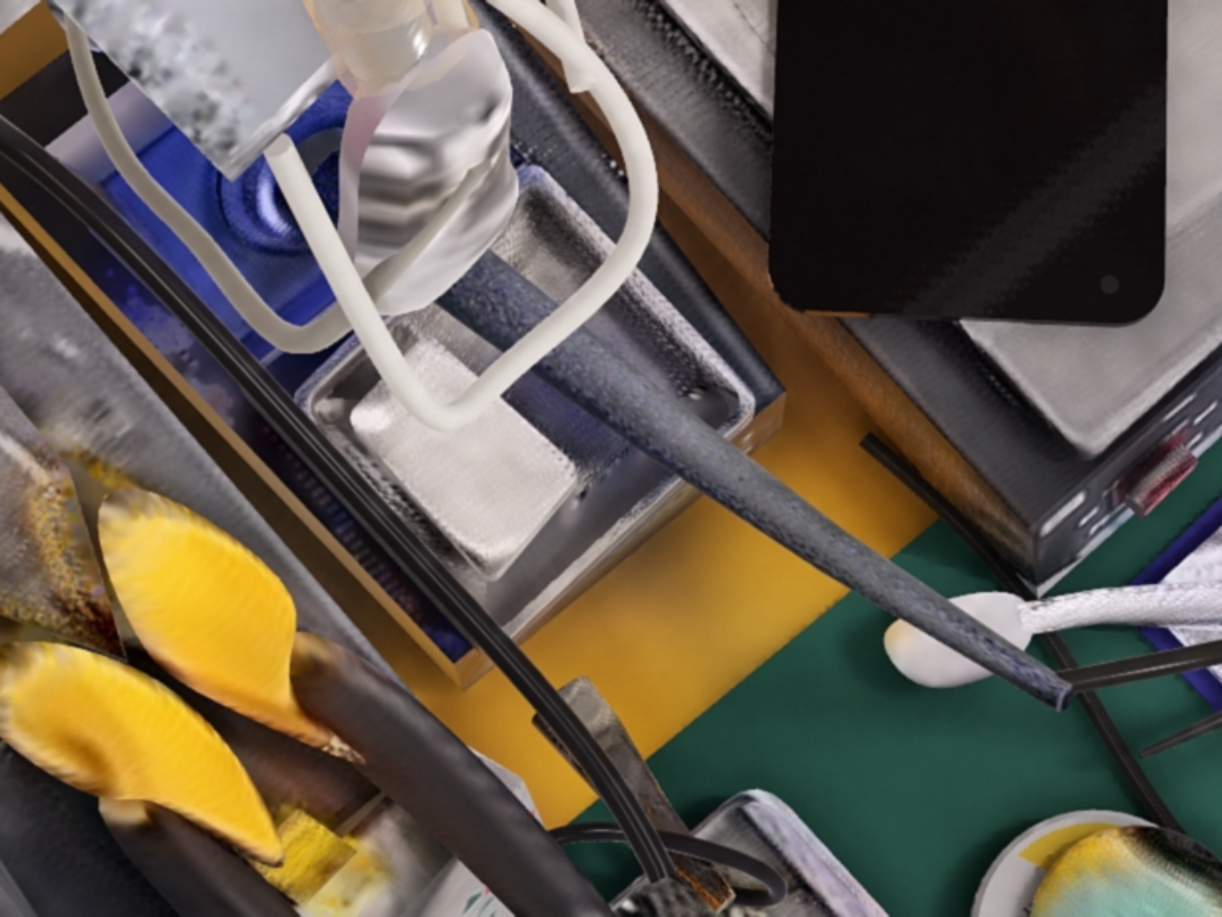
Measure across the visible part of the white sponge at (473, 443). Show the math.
True span: about 2.5 cm
Edges: (417, 503), (509, 405)
Apparent span = sqrt((509 - 417)^2 + (503 - 405)^2) = 134 px
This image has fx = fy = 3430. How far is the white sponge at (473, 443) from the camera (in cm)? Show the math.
Depth = focal length * true span / apparent span = 3430 * 2.5 / 134 = 64.0 cm
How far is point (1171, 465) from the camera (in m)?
0.665
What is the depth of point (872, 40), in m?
0.658
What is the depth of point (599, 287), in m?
0.393
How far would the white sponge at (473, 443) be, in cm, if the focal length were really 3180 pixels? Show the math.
Depth = focal length * true span / apparent span = 3180 * 2.5 / 134 = 59.3 cm
